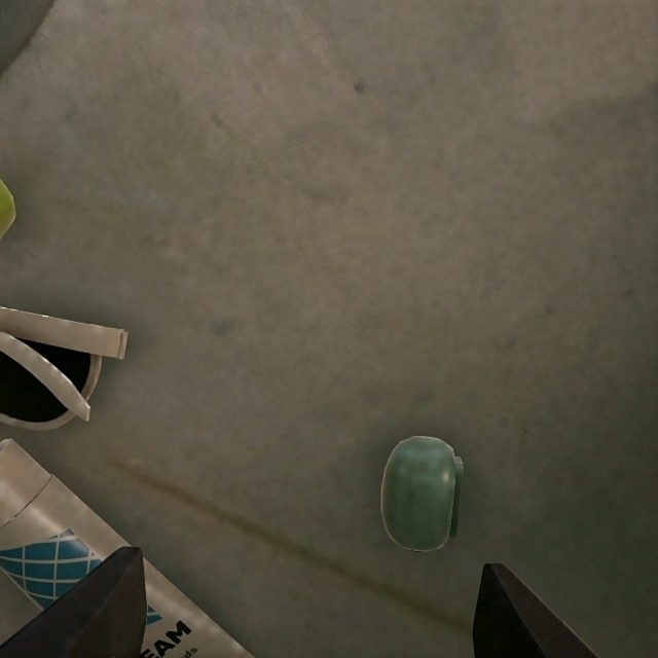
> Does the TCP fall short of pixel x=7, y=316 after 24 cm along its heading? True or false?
False.
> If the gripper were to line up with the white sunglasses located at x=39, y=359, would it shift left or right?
Left.
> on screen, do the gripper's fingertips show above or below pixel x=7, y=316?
Below.
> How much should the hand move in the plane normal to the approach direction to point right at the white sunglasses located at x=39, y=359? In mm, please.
Left: 86 mm, down: 23 mm.
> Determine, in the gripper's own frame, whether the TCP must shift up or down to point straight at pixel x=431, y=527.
Down.
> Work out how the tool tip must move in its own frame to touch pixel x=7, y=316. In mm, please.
Left: 98 mm, down: 14 mm, forward: 123 mm.
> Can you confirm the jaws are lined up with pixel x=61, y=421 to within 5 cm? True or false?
False.
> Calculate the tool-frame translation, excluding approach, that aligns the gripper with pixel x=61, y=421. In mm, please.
Left: 86 mm, down: 50 mm.
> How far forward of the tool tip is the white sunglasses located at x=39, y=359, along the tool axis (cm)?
11.3 cm.
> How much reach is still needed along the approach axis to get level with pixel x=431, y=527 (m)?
0.096 m.
